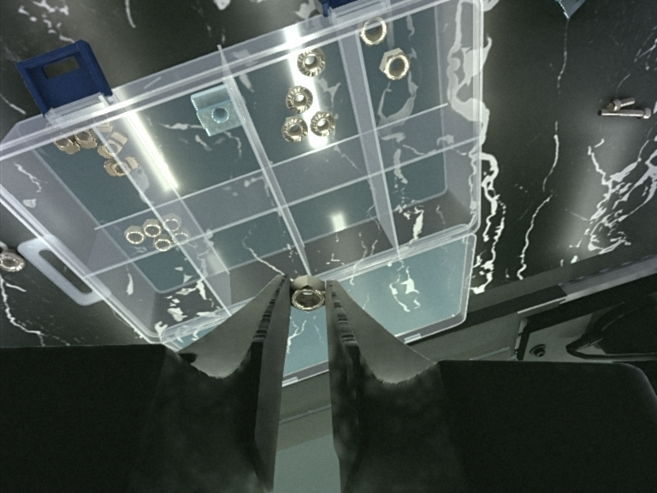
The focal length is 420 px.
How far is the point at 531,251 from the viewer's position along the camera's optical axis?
33.3cm

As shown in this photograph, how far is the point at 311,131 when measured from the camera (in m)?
0.211

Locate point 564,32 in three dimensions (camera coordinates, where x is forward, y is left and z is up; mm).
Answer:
(215, -121, 110)

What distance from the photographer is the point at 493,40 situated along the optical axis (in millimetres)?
209

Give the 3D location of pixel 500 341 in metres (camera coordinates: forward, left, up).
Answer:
(0.414, -0.169, -0.094)

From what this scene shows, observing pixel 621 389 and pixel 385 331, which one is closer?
pixel 621 389

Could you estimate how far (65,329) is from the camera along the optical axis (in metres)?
0.272

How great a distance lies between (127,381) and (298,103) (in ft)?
0.613

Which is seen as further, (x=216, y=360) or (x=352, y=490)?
(x=352, y=490)

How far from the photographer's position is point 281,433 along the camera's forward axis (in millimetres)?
429

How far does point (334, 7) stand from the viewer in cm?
16.0

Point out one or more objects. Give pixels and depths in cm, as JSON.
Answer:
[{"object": "small nut", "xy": [297, 284], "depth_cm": 14.4}, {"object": "hex nut", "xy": [405, 62], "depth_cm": 19.8}, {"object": "silver screw", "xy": [640, 115], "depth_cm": 25.8}, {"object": "flange nut", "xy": [306, 70], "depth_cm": 19.0}]

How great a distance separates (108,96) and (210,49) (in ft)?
0.161

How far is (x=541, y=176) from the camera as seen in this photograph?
280 mm

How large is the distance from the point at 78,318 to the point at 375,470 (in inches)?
10.40

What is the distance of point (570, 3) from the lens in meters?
0.198

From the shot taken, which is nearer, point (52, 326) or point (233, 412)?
point (233, 412)

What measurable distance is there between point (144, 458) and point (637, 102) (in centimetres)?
32.1
